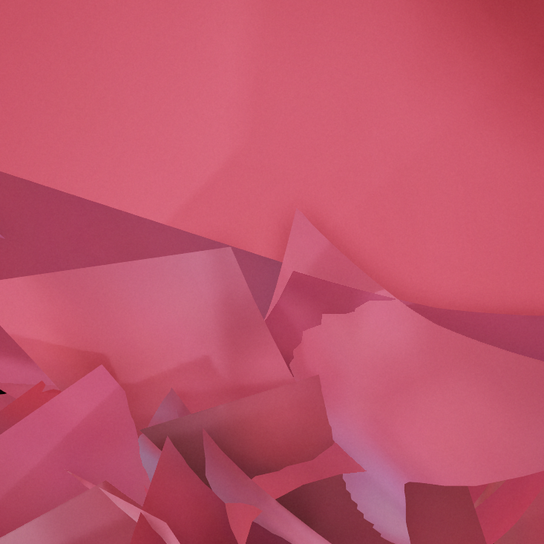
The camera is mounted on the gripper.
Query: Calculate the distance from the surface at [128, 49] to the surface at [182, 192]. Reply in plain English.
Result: The 3D distance between the surface at [128, 49] and the surface at [182, 192] comes to 0.3 in.
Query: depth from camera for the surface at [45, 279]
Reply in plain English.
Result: The camera's distance to the surface at [45, 279] comes out to 1.0 in.
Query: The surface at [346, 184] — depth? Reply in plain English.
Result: From the viewpoint of this photo, the surface at [346, 184] is 1.0 in away.
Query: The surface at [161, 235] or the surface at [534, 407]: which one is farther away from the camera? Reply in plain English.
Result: Given the surface at [161, 235] and the surface at [534, 407], the farther one from the lens is the surface at [161, 235].
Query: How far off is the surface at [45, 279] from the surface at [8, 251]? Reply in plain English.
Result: As the crow flies, the surface at [8, 251] to the surface at [45, 279] is 2.3 in.
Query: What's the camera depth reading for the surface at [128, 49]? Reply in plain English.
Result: The range from the camera to the surface at [128, 49] is 0.9 in.
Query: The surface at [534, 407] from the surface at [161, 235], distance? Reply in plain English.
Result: The direct distance between the surface at [534, 407] and the surface at [161, 235] works out to 2.6 in.
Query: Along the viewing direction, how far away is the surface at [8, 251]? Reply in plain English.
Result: The range from the camera to the surface at [8, 251] is 2.9 in.
